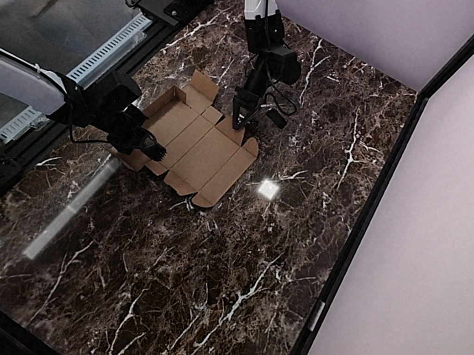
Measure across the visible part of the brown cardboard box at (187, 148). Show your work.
Actual size ≈ 29.4 cm
Endpoints: (150, 104), (225, 192)
Apparent size = √((225 − 150)² + (192 − 104)²) = 116 px
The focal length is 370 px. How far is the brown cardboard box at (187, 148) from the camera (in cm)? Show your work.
Depth = focal length × actual size ÷ apparent size = 370 × 29.4 ÷ 116 = 93.8 cm
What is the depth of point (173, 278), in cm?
78.7
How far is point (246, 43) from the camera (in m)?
1.112
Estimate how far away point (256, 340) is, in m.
0.760
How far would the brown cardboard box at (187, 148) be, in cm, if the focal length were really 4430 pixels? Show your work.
Depth = focal length × actual size ÷ apparent size = 4430 × 29.4 ÷ 116 = 1122.8 cm
